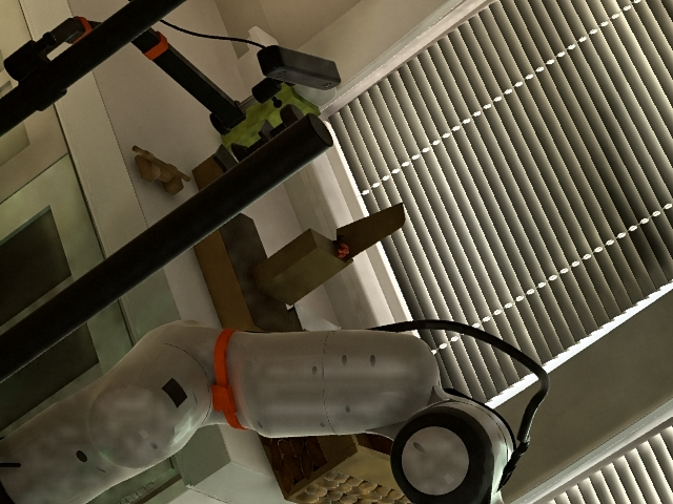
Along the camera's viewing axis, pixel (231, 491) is two hundred eighty-three centimetres out.
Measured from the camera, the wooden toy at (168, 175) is three hundred seven centimetres away.
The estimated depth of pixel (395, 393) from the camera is two hundred thirty-four centimetres.
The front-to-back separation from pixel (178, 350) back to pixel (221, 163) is seventy-two centimetres.
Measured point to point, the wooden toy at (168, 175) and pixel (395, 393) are eighty-two centimetres apart.
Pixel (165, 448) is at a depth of two hundred thirty-five centimetres.
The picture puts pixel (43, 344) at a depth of two hundred centimetres.
